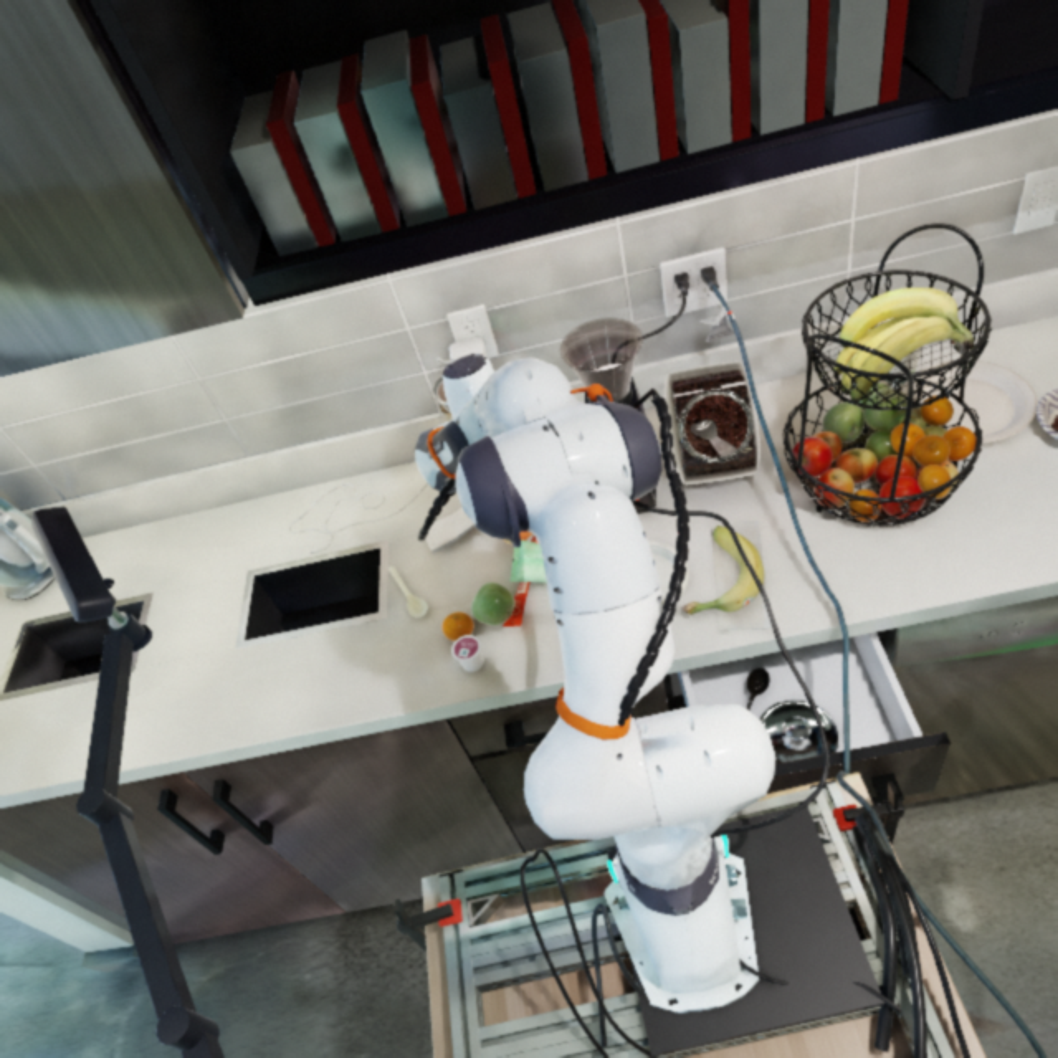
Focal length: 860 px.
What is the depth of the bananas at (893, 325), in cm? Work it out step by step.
True span ≈ 16.8 cm
Edge pixels: (841, 331), (958, 318)
Span in the image = √((958 - 841)² + (331 - 318)²) = 118 px
Distance = focal length × true span / span in the image = 860 × 16.8 / 118 = 122.4 cm
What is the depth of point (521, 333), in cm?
159.4
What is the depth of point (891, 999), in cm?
99.5
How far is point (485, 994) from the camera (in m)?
1.131
